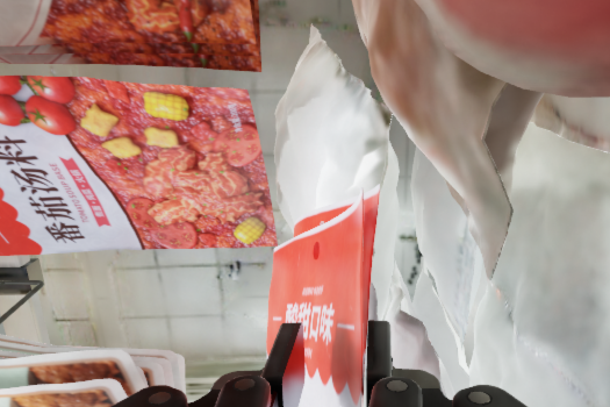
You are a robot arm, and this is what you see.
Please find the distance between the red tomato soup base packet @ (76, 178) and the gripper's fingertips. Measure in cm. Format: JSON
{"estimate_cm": 24.5}
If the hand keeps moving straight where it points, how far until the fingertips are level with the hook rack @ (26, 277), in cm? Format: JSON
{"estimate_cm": 25.1}
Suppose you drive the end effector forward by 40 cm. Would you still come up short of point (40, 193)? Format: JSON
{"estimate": false}
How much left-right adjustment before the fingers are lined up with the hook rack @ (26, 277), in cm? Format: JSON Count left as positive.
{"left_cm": 29.0}
